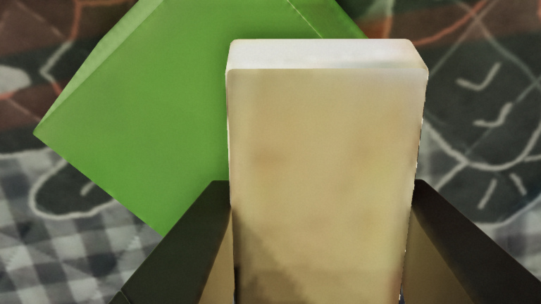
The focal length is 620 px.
- point column 397, row 256 camera range (cm): 10.5
- spatial distance point column 101, row 50 to point column 237, row 286 (cm): 7.5
- point column 494, row 269 to point column 439, row 237 dist (cm): 1.0
- closer: point column 101, row 50 or point column 439, row 237: point column 439, row 237
